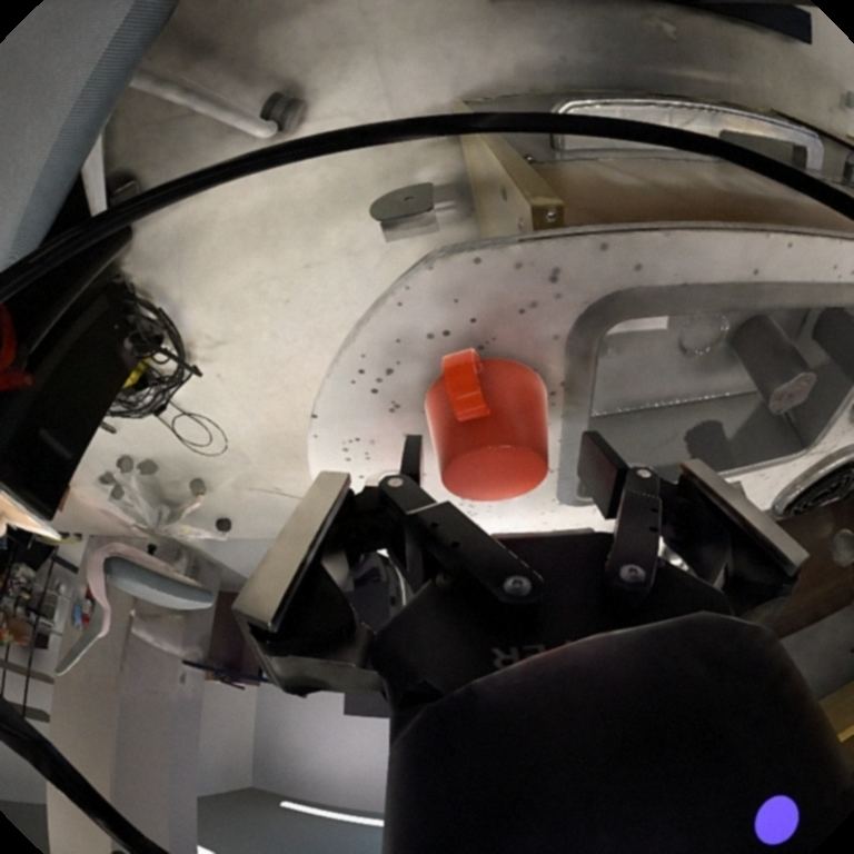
Input: Which one's closer to my fingers, the point at 825,340 or the point at 797,368?
A: the point at 797,368
B: the point at 825,340
Output: A
Input: By how much, and which way, is the dark grey cylinder at 792,379 off to the side of the gripper?
A: 20.2 cm to the left
B: 20.2 cm to the right
Output: B
Input: Could you estimate how far the point at 612,351 is from the fingertips of the gripper?
A: 87.1 cm
B: 46.7 cm
C: 13.5 cm
D: 25.1 cm
Output: C
Input: What's the remaining forward stroke to the dark grey cylinder at 792,379? [cm]
Output: 2.2 cm
